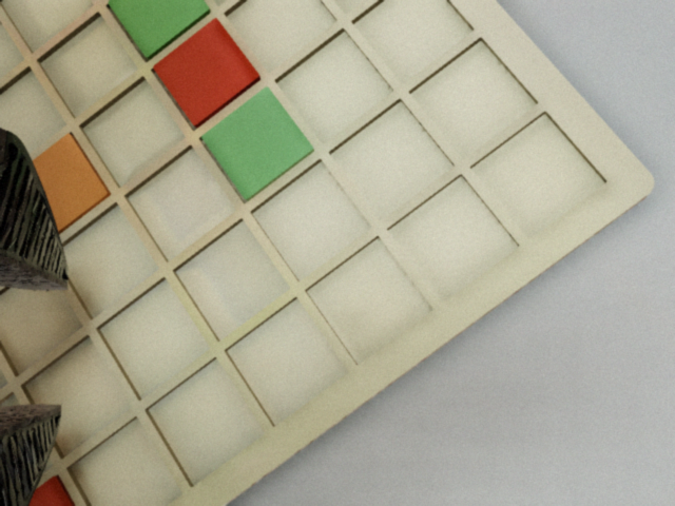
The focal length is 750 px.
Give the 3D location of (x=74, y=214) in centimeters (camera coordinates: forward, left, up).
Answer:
(23.0, 8.1, 1.2)

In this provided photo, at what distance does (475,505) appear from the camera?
198 mm

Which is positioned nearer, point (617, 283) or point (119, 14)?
point (617, 283)

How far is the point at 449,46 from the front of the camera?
0.721ft

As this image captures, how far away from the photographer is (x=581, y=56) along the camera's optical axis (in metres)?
0.214

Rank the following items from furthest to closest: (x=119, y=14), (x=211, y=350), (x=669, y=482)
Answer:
(x=119, y=14) > (x=211, y=350) > (x=669, y=482)

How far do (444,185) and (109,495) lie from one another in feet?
0.431

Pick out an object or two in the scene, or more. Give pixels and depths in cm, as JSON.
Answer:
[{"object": "red tile", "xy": [212, 84], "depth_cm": 22.9}, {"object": "green tile", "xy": [261, 138], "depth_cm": 22.2}]

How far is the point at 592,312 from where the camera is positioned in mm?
201

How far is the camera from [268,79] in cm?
22.7

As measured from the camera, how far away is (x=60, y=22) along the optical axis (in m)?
0.248

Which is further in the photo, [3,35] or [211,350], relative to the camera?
[3,35]

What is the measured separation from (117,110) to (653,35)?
0.162 m

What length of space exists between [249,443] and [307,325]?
3.7 cm

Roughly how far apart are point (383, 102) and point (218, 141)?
0.051 m

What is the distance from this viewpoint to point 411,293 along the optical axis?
0.209 meters

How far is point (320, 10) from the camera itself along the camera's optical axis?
0.230m

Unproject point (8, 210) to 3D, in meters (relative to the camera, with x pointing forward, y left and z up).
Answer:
(0.152, 0.067, 0.009)
